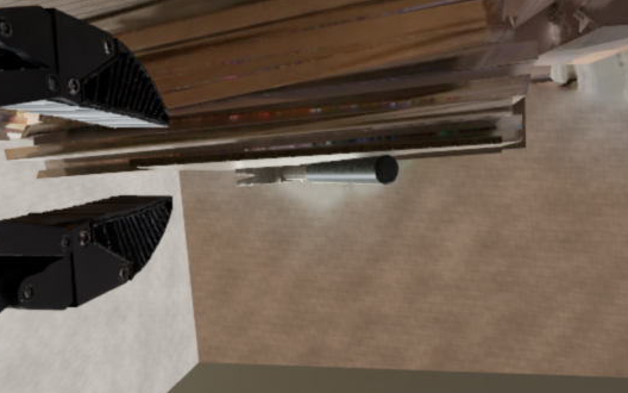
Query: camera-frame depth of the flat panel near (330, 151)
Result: about 23.9 centimetres
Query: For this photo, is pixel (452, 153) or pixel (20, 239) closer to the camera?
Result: pixel (20, 239)
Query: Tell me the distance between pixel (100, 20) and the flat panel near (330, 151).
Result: about 47.7 centimetres
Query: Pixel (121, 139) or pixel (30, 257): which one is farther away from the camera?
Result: pixel (121, 139)
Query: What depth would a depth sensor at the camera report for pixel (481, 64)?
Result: about 41.4 centimetres
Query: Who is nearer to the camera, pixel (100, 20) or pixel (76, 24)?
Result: pixel (76, 24)
